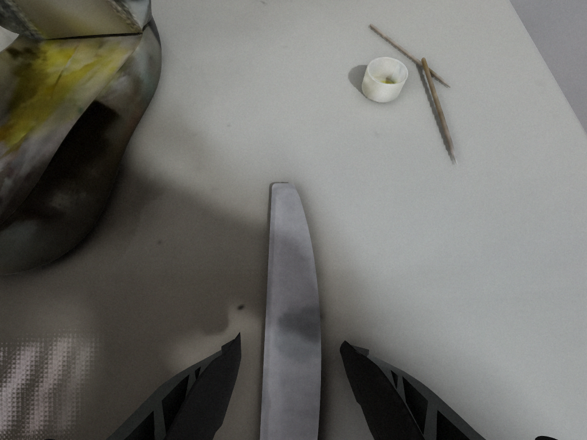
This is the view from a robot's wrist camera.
what is distance between the grey nail file at column 284, row 365 and the white bottle cap at column 391, row 75
A) 36.0 centimeters
B) 22.4 centimeters
C) 14.0 centimeters
B
what is distance of the white bottle cap at column 391, row 75 to the camera
A) 30.0 centimeters
B) 19.8 centimeters
B
What's the length of the vector from the point at column 364, row 361 to the wooden stick at column 424, row 65?
A) 12.8 centimeters
B) 23.1 centimeters
B
checking depth order, the point at column 139, row 40 or the grey nail file at column 284, row 365 nearer the camera?
A) the grey nail file at column 284, row 365
B) the point at column 139, row 40
A
Who is nearer to the camera, the point at column 574, row 133 or the point at column 8, row 380?
A) the point at column 8, row 380
B) the point at column 574, row 133
A
